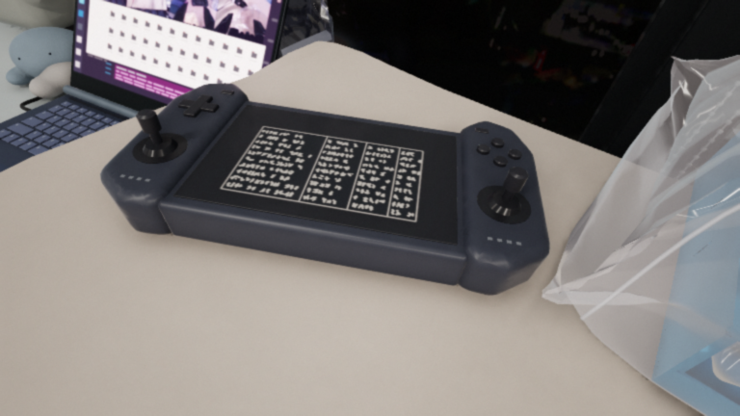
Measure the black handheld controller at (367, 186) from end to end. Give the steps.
Actual size ~ 20.5 cm
Edge pixels: (128, 143), (545, 218)
Apparent size = sqrt((545 - 128)**2 + (218 - 143)**2) = 424 px
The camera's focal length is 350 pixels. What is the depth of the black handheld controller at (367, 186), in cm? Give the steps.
Depth = focal length * actual size / apparent size = 350 * 20.5 / 424 = 16.9 cm
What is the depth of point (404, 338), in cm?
14.5
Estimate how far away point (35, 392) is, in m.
0.123
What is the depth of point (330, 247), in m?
0.155
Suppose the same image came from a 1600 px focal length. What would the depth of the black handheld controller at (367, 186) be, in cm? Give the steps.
Depth = focal length * actual size / apparent size = 1600 * 20.5 / 424 = 77.4 cm
